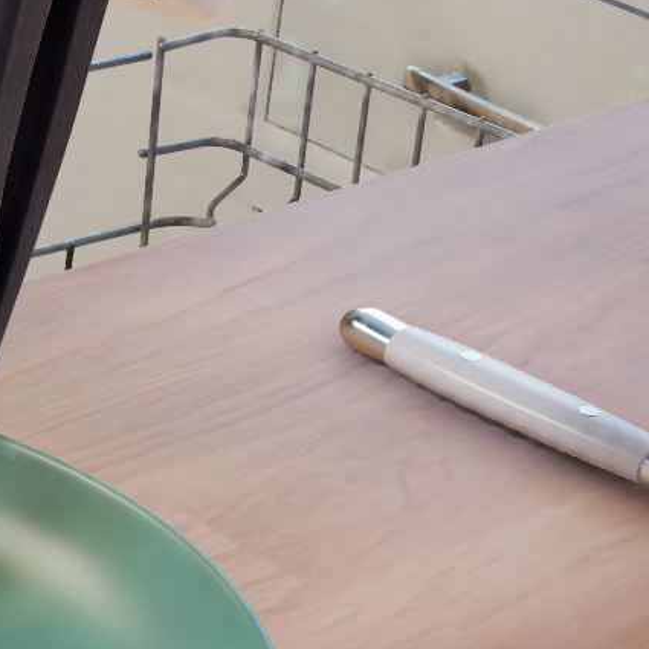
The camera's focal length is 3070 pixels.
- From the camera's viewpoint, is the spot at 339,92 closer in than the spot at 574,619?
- No
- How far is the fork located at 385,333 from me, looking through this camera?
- Around 0.719 m.
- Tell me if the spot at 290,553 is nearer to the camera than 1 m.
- Yes
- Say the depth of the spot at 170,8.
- Looks like 0.606 m.
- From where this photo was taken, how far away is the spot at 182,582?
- Depth: 0.497 m.
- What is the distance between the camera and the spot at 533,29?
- 1.334 m or so.
